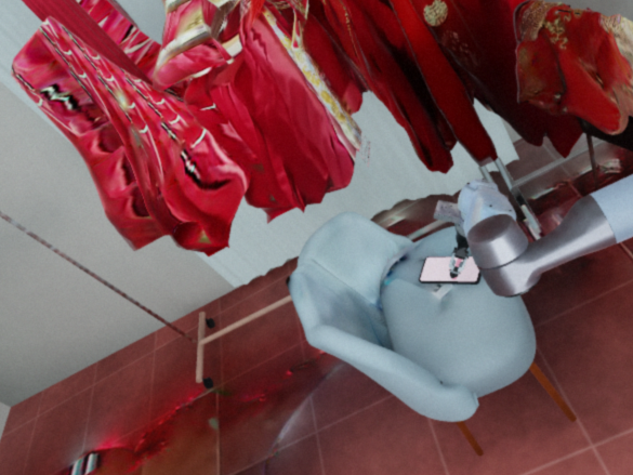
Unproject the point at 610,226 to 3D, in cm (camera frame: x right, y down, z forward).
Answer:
(44.6, -1.6, 87.1)

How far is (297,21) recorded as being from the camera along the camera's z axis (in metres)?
1.373

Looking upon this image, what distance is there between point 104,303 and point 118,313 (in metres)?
0.096

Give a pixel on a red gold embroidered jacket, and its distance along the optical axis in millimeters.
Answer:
(568, 73), 1360 millimeters

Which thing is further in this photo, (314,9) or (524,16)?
(314,9)

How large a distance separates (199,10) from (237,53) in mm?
194

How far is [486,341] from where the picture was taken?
1402mm

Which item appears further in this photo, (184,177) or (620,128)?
(184,177)

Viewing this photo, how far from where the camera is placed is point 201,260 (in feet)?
9.035

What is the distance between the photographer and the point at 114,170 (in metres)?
1.487

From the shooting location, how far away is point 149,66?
1.745m

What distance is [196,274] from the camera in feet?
9.230

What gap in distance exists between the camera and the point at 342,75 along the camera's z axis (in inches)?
60.62

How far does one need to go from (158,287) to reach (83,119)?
154.5 cm

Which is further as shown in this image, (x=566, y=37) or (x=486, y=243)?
(x=566, y=37)

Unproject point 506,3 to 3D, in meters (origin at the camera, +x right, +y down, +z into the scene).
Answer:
(0.486, -0.597, 1.462)

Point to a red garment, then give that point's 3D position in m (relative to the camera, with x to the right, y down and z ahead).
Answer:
(289,145), at (-0.073, -0.249, 1.555)

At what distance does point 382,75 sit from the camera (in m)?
1.507

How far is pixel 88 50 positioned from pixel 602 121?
1.266 meters
